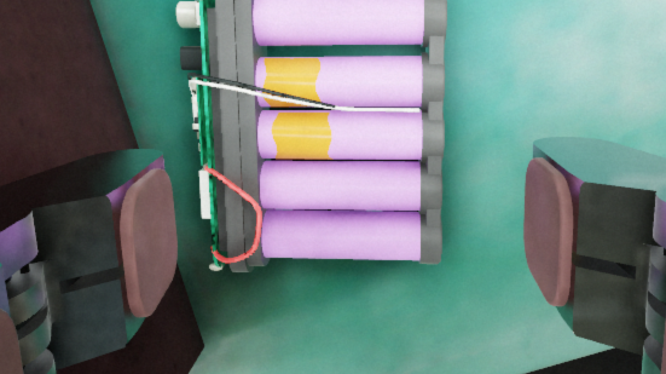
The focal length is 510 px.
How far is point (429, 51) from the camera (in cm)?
18.1
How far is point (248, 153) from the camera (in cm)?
18.9
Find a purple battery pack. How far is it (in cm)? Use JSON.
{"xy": [231, 62], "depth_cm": 18.2}
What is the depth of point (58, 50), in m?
0.18
